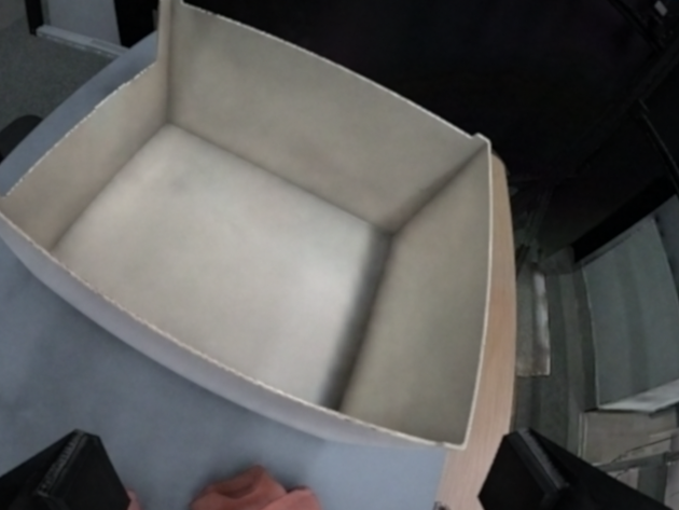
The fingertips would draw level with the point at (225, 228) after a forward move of 23.2 cm.
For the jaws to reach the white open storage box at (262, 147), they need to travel 3.8 cm left, 7.3 cm up and 26.7 cm forward.
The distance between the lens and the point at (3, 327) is 19.1 cm.
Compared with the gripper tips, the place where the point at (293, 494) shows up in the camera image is lower.
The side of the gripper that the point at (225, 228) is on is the left.
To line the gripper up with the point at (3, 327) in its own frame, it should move 23.4 cm left and 5.5 cm down.
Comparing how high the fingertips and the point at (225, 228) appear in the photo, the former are lower.
